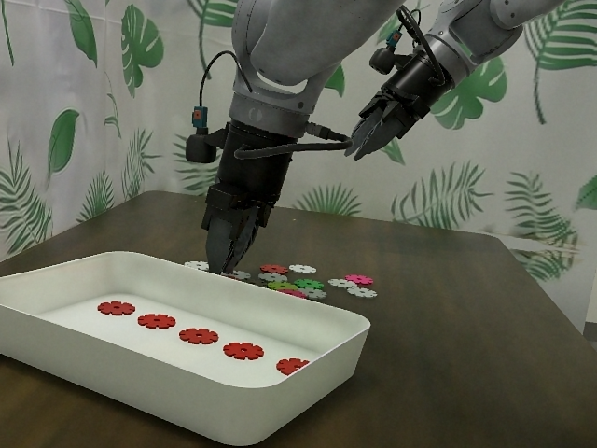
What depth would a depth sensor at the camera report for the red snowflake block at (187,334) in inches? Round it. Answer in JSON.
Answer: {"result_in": 23}
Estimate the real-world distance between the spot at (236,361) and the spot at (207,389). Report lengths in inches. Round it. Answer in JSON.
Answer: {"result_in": 5}
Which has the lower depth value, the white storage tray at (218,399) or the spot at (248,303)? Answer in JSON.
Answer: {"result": "white storage tray at (218,399)"}
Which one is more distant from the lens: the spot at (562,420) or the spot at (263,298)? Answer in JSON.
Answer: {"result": "spot at (263,298)"}
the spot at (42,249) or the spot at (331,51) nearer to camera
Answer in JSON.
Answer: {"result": "spot at (331,51)"}
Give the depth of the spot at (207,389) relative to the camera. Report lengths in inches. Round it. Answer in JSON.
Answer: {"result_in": 17}
